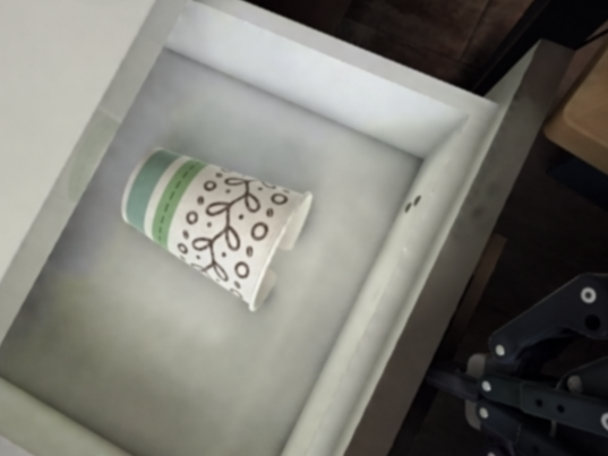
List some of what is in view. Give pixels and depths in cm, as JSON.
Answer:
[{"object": "paper cup", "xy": [217, 229], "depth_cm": 32.6}]

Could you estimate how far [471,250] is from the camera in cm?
29.8

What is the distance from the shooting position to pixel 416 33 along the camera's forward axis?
1.23 m

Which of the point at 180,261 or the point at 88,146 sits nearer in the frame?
the point at 88,146

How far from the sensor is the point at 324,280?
39.8 centimetres

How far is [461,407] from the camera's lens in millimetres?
1091

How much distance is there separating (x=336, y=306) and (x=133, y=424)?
0.577 ft

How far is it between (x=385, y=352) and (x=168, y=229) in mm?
155

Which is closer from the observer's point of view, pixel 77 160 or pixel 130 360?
pixel 77 160

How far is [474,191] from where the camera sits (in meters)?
0.30

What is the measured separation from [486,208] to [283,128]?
175 millimetres

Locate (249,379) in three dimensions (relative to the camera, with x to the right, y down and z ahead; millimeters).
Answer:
(-42, 112, 380)

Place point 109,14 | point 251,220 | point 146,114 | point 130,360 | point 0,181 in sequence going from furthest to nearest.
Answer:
point 146,114
point 130,360
point 251,220
point 109,14
point 0,181

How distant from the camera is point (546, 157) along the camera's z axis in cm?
120.0

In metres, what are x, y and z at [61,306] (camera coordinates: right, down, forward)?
(-0.189, 0.061, 0.376)

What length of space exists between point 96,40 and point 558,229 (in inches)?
43.46

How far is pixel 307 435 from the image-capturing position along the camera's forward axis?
0.32 metres

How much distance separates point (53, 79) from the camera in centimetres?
25.1
